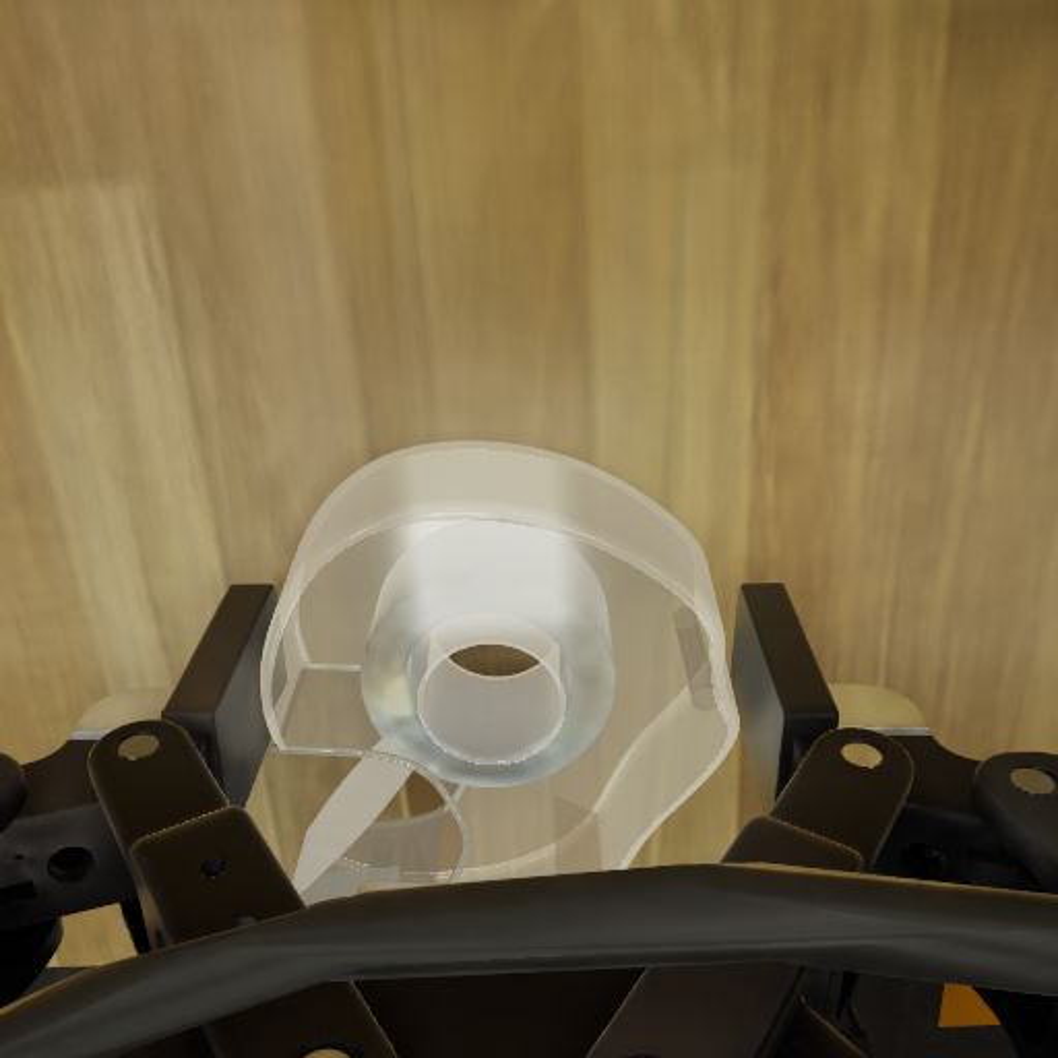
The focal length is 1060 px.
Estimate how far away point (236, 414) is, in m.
0.180
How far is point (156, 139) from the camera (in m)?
0.162
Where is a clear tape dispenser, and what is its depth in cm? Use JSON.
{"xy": [600, 596], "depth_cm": 15.1}
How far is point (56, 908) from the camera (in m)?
0.128
